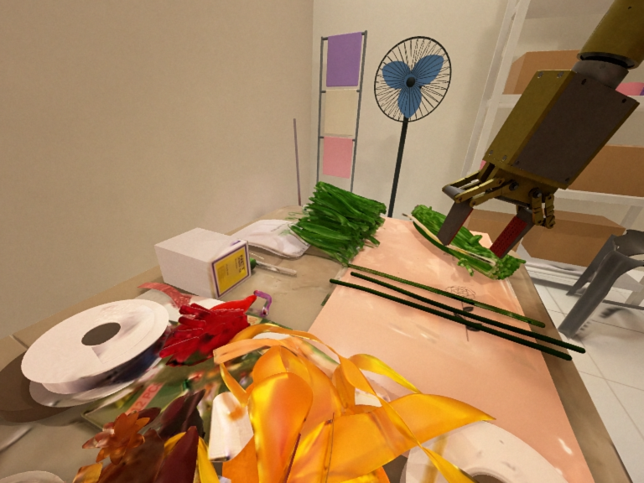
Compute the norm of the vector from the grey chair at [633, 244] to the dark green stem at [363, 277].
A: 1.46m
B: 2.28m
A
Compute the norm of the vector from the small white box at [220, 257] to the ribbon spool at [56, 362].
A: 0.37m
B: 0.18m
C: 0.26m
B
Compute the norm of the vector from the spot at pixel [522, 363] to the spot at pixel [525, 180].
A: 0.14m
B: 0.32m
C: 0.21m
C
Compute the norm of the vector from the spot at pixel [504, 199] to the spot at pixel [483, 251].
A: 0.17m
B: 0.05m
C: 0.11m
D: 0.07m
A
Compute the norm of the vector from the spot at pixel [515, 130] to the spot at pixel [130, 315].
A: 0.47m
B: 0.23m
A
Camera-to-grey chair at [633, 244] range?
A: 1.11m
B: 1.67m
A
